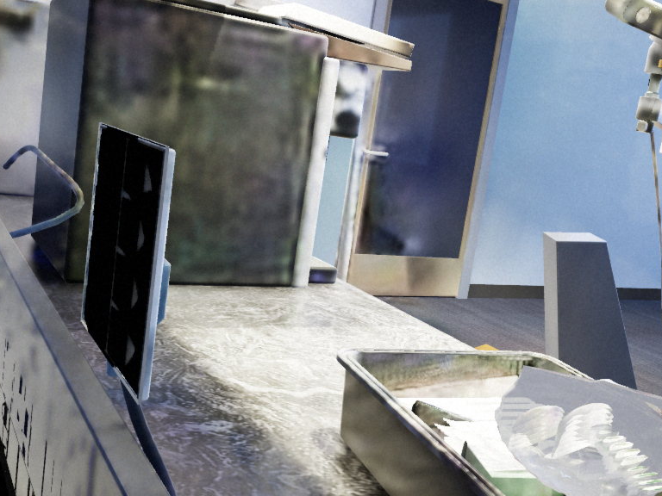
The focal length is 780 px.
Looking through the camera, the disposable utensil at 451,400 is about 28.1 in away.
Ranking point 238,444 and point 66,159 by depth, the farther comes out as point 66,159.
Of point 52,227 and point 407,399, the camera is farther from point 52,227.
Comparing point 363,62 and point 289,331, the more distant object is point 363,62.
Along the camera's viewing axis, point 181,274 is 46.2 in out.
